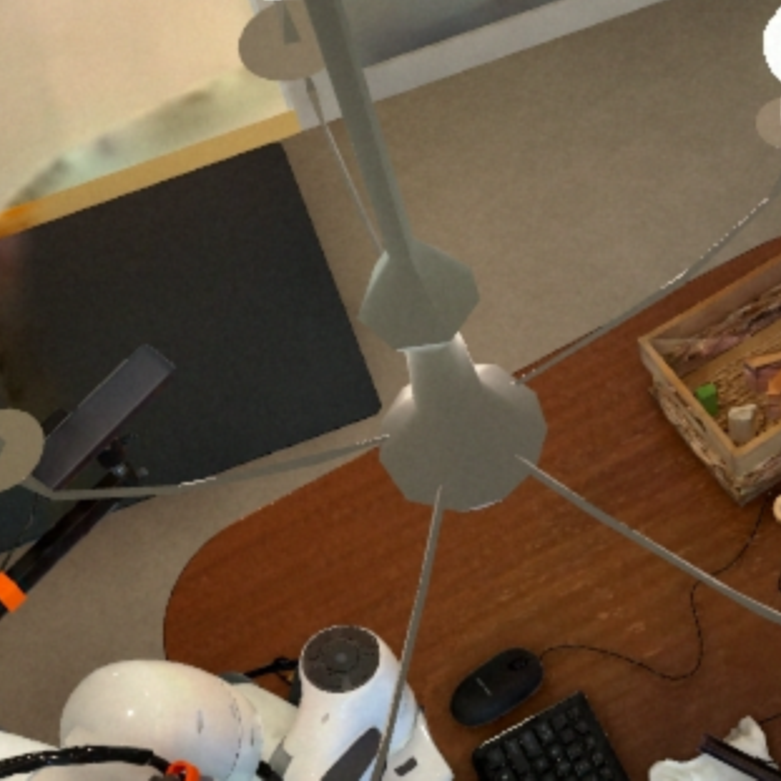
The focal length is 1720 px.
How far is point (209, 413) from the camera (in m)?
3.034
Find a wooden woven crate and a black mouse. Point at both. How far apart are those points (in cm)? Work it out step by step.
Wooden woven crate: at (704, 350), depth ~ 204.5 cm
Black mouse: at (478, 691), depth ~ 184.9 cm
Gap in the image plane ~ 45.0 cm
Depth gap = 204.5 - 184.9 = 19.6 cm
Straight-line distance = sqrt(gap in the image plane**2 + depth gap**2) = sqrt(45.0**2 + 19.6**2) = 49.1 cm
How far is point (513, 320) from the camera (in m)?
3.072
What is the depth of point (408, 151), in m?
3.317
